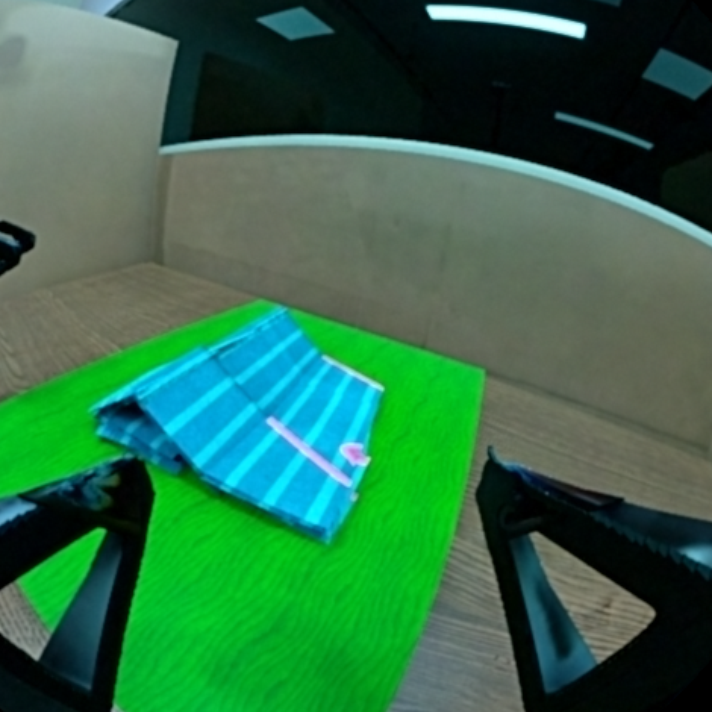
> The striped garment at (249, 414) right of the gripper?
nope
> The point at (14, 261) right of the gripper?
nope
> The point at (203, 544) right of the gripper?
nope
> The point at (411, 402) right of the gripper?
yep
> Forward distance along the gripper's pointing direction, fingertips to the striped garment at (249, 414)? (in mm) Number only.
148
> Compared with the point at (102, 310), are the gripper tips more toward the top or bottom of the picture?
bottom
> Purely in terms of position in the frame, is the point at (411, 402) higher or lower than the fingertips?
higher
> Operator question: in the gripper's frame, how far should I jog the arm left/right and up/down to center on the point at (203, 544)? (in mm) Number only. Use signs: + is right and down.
-64, 95
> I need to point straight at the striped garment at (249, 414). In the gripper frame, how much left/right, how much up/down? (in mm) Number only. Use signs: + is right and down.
-49, 66
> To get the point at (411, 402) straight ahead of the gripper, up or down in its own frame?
down
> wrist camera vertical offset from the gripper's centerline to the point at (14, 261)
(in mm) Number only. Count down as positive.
-62
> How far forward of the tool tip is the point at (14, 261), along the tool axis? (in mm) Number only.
134
